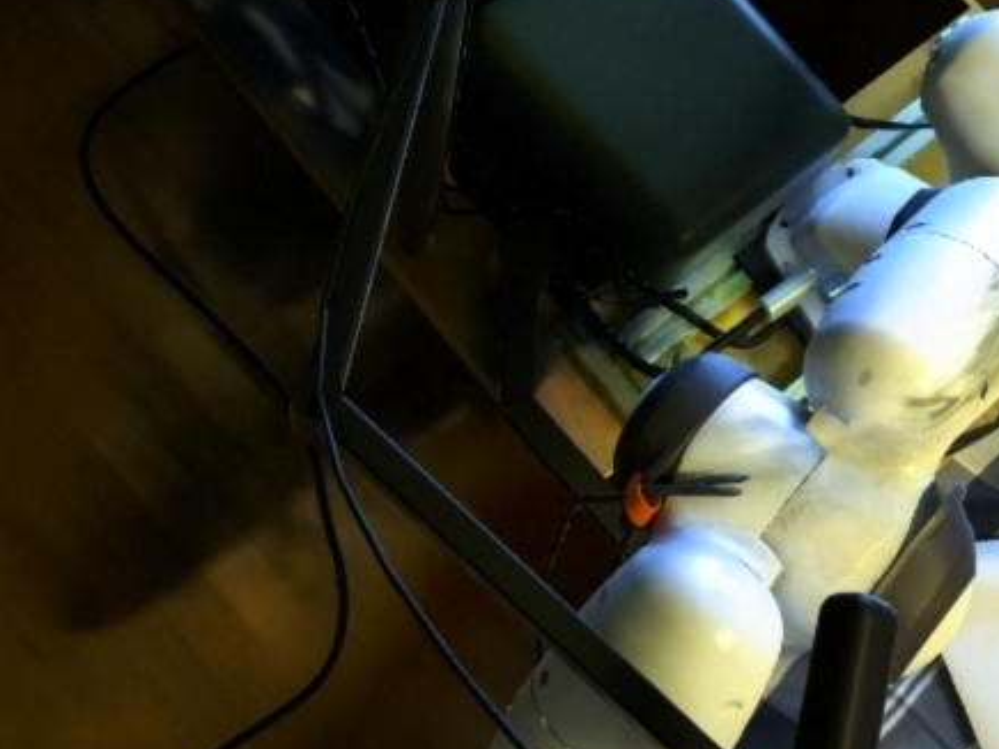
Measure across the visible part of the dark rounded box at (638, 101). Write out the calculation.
True size ≈ 22.7 cm
Opposite edges: (549, 178), (753, 4)
Size in the image = √((753 − 549)² + (178 − 4)²) = 268 px
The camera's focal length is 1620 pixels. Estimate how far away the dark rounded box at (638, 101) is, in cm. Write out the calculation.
Depth = focal length × true size / size in the image = 1620 × 22.7 / 268 = 137.2 cm
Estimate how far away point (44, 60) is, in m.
2.098
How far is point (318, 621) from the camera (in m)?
1.922
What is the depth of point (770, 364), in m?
1.390
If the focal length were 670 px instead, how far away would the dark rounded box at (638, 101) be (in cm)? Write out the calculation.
Depth = focal length × true size / size in the image = 670 × 22.7 / 268 = 56.8 cm
